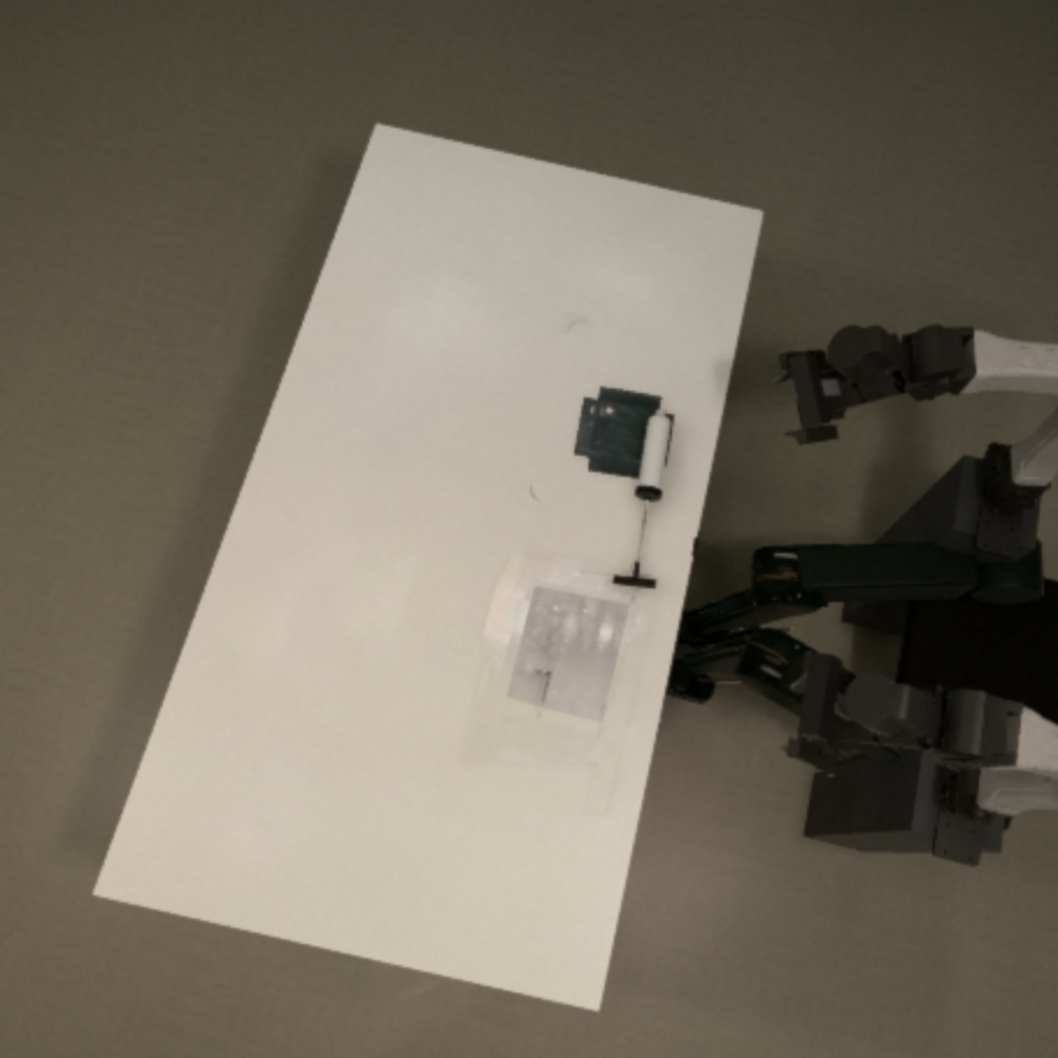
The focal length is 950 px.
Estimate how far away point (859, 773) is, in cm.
178.6
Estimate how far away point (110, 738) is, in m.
2.06
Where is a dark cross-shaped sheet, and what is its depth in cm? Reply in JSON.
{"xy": [605, 440], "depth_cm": 152.5}
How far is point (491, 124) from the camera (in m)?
2.59
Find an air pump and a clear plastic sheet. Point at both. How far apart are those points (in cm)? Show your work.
Air pump: pixel (652, 461), depth ≈ 147.5 cm
Clear plastic sheet: pixel (535, 689), depth ≈ 140.1 cm
Difference across the image ≈ 38.5 cm
Depth difference = 147.5 - 140.1 = 7.4 cm
Distance = √(difference across the image² + depth difference²) = √(38.5² + 7.4²) = 39.2 cm
